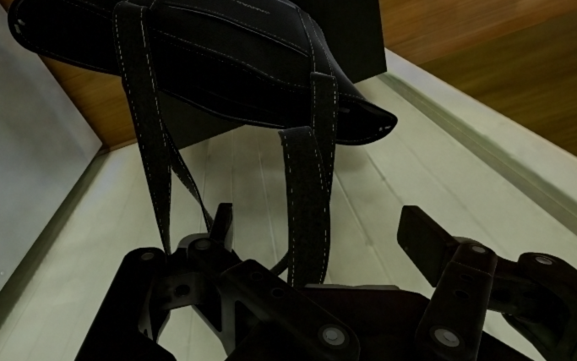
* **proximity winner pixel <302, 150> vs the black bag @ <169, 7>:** pixel <302, 150>
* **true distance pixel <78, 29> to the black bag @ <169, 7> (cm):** 14.5
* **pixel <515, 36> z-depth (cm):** 119.3
